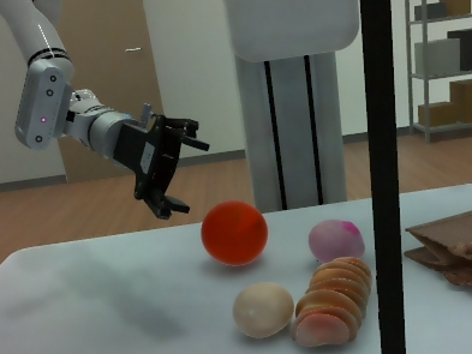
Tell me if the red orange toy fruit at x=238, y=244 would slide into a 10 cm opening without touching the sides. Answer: Yep.
